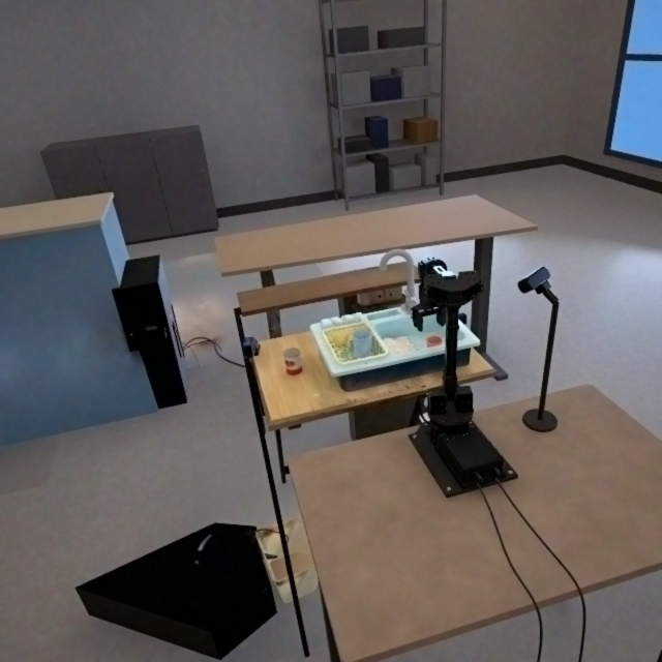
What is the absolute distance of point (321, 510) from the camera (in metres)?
1.05

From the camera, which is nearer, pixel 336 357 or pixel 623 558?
pixel 623 558

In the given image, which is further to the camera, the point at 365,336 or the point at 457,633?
the point at 365,336

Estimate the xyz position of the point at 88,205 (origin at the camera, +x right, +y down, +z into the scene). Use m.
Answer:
(-1.065, -0.552, 2.330)

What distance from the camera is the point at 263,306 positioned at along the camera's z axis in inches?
63.84

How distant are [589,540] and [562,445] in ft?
0.81

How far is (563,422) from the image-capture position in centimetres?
121.4

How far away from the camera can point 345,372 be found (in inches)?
50.07

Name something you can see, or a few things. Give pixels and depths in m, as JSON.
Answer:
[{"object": "blue cup", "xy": [363, 338], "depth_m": 1.397}, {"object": "yellow dish rack", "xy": [341, 337], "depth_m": 1.435}, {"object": "toy faucet spout", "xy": [413, 302], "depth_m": 1.480}]

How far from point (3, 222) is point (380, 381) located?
1.81 m

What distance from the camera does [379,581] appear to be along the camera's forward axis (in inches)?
35.65

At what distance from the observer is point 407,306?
150.8cm

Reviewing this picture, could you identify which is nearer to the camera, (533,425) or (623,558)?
(623,558)

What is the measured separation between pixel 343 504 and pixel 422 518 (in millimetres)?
157

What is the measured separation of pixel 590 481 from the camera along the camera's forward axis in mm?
1057

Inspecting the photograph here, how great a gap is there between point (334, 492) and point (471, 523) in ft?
0.90

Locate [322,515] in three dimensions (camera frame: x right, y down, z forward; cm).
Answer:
(-1.7, 36.2, 104.0)

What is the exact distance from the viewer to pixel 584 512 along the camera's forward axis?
993 mm
